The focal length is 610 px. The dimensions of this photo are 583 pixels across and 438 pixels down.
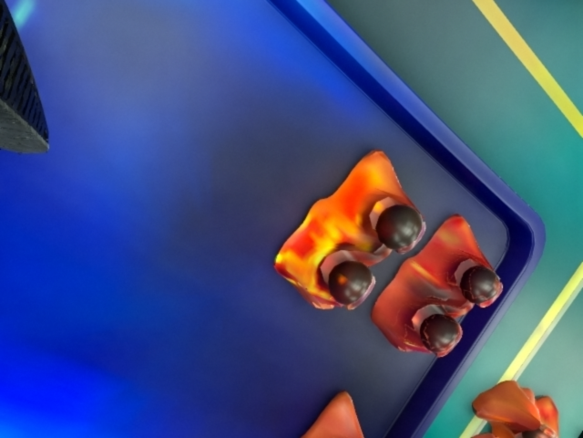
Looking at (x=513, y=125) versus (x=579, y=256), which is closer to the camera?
(x=513, y=125)

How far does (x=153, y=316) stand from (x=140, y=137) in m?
0.079

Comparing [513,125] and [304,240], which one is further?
[513,125]

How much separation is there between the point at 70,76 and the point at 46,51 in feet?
0.037

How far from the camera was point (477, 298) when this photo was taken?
0.299 m

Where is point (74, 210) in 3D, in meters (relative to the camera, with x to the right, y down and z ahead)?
(-0.083, -0.003, 0.232)

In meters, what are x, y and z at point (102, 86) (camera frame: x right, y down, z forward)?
(-0.069, -0.048, 0.221)

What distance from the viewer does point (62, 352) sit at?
249mm

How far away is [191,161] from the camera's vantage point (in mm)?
247

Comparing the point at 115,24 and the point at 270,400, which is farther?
the point at 270,400

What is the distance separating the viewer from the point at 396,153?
29.7 cm

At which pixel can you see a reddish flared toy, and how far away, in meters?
(450, 286), 0.309 meters

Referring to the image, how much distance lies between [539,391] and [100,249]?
0.341 metres

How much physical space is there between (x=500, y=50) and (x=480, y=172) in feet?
0.205

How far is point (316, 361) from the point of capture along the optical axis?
0.319 m

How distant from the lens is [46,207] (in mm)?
226

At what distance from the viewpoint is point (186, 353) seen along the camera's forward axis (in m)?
0.278

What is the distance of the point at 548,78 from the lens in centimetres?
33.2
